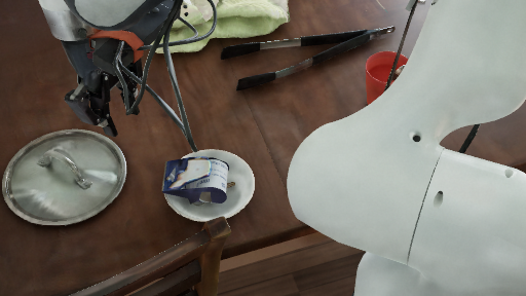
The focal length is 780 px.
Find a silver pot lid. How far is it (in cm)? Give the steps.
Pixel: (62, 171)
Endpoints: (3, 177), (126, 177)
Apparent size = 126 - 3 = 123 px
Actual size ≈ 19.2 cm
Distance from the camera = focal length · actual size / apparent size = 780 · 19.2 / 123 = 121.8 cm
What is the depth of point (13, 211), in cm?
117.2
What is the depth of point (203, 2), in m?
1.432
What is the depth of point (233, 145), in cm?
126.4
